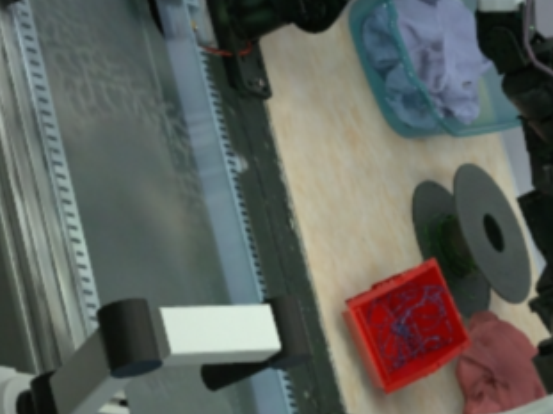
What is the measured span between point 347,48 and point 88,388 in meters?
1.326

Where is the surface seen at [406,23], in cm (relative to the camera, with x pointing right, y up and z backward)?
(17.5, 24.7, -370.6)

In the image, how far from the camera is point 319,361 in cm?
323.4

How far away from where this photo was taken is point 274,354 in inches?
95.36

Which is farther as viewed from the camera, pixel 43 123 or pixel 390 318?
pixel 390 318

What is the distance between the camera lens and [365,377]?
10.902ft

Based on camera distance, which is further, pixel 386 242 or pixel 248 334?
pixel 386 242

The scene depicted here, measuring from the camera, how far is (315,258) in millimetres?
3326

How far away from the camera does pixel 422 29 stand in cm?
371.3

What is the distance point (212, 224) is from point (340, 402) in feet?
0.852

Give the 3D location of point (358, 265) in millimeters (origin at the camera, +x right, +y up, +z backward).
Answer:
(102, -73, -3422)

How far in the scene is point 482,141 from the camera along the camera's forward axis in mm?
3935

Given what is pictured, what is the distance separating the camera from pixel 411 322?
344.6cm

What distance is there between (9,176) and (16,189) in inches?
0.57

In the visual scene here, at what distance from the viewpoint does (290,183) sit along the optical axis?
3343 millimetres

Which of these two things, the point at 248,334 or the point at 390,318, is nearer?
the point at 248,334

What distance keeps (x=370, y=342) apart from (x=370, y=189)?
0.307m

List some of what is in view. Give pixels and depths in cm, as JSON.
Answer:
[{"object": "dark grey round spool", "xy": [475, 246], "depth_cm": 358.8}]
